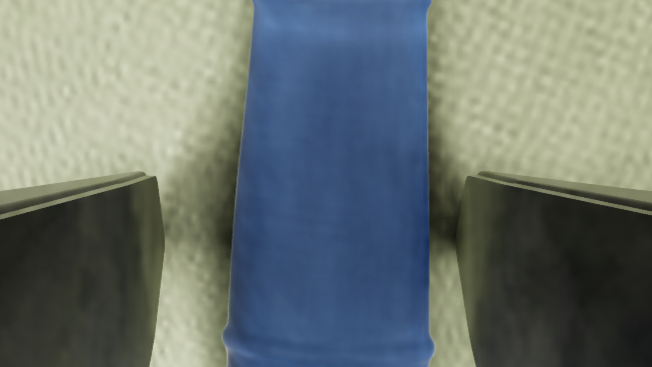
The distance from the camera to the spot at 220,115 is 12.0 centimeters.
Seen from the camera, of the spot at 576,186 and the spot at 489,91 the further one is the spot at 489,91.
Between the spot at 39,62 and the spot at 17,280, the object deeper in the scene is the spot at 39,62.
The spot at 441,313 lies at roughly 12.4 centimeters from the camera.
From the look of it, the spot at 243,238 is 11.3 centimeters from the camera.
